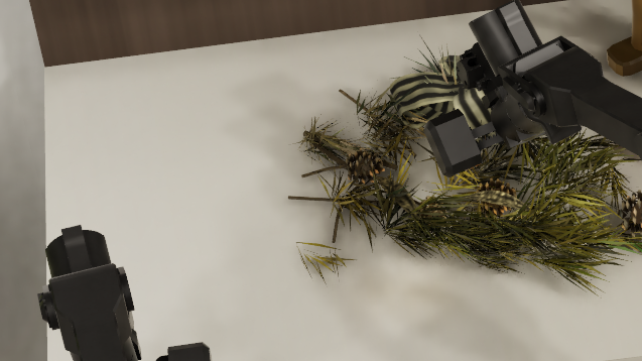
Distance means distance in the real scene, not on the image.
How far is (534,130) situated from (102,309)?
1.930 feet

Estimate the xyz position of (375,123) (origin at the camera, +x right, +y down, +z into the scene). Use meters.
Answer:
(0.059, -0.062, 3.142)

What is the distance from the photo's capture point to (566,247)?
2.953 metres

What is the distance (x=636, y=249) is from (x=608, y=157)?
100mm

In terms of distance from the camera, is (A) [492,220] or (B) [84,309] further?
(A) [492,220]

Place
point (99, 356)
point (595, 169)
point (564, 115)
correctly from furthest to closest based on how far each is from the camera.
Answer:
point (595, 169) → point (564, 115) → point (99, 356)

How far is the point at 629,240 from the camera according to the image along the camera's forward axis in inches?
118.79

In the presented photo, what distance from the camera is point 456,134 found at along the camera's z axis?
297.4 cm

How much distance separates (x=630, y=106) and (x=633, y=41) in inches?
19.07

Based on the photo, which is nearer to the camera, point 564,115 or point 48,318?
point 48,318

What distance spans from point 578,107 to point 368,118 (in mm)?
418

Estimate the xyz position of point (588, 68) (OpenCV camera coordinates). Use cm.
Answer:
(25.9, -10.9, 280.9)

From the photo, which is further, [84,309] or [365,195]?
[365,195]

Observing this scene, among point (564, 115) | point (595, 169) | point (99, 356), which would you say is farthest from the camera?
point (595, 169)

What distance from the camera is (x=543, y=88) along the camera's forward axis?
2.807 metres

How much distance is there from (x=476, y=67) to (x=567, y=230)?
0.192 metres

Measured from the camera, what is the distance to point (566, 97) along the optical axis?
2.791 metres

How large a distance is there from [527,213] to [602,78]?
0.934 ft

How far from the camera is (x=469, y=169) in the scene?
10.096 ft

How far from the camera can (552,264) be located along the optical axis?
2.956 meters

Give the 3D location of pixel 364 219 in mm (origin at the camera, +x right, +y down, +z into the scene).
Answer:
(46, 41, 3038)

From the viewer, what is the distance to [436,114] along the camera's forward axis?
3.151m

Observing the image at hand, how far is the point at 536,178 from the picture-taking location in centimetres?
309.4
